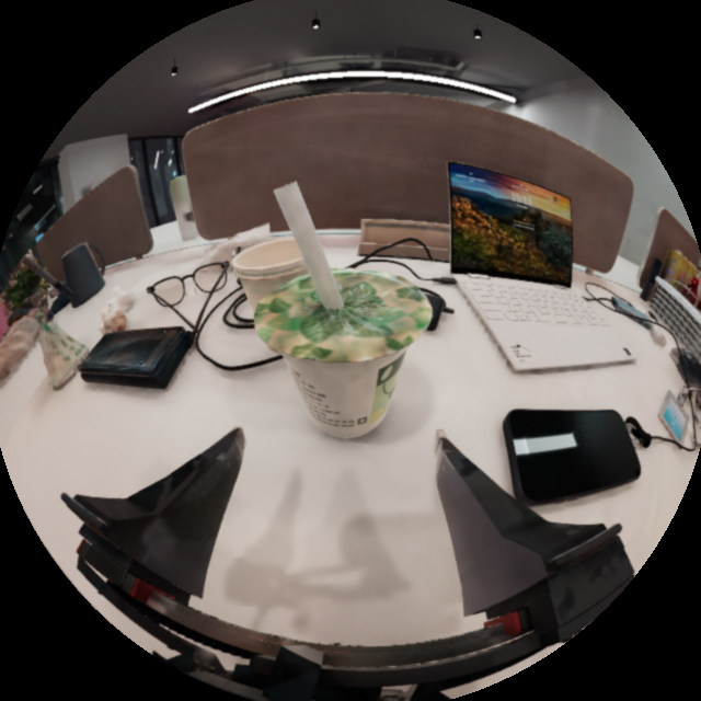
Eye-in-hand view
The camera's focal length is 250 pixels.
Prompt: The black phone at x=547, y=437 or the small bag at x=73, y=355: which one is farther away from the camera?
Response: small bag

Prompt: How far away does the point at x=435, y=536 sit from the point where this was shot, in inches? Leave out the unit.
Response: 4.6

Prompt: Next: the point at x=385, y=483 or the white laptop at x=513, y=259, which is closer to the camera?
Response: point at x=385, y=483

Prompt: Tell me the distance from the viewpoint to the point at x=263, y=280. Report lengths in inches. Leave out the unit.
Response: 7.0

Prompt: Checking: how far is the point at x=340, y=599 from my camera right now, in inches? Leave out the unit.
Response: 3.5

Prompt: How much further from the lens than the point at x=296, y=264 is the point at x=567, y=221, in inches? Leave out the unit.
Response: 5.6

Prompt: From where this photo was taken, how far away is the point at x=343, y=248, in inches? Leave out the unit.
Response: 18.7

